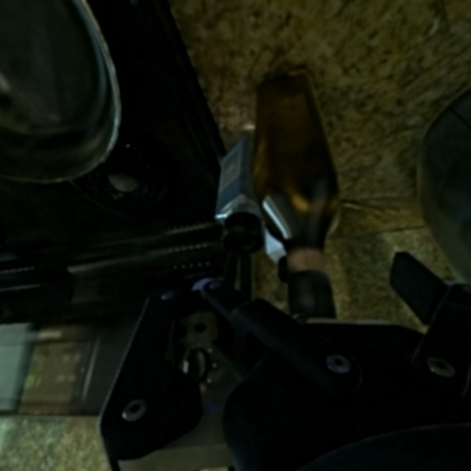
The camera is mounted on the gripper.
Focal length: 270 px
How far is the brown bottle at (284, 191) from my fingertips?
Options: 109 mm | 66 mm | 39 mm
66 mm
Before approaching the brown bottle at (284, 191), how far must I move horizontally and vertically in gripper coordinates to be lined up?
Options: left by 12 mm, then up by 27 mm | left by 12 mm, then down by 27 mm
left by 12 mm, then up by 27 mm
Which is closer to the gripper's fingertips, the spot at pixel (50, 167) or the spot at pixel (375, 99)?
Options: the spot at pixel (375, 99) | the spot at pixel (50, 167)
the spot at pixel (375, 99)
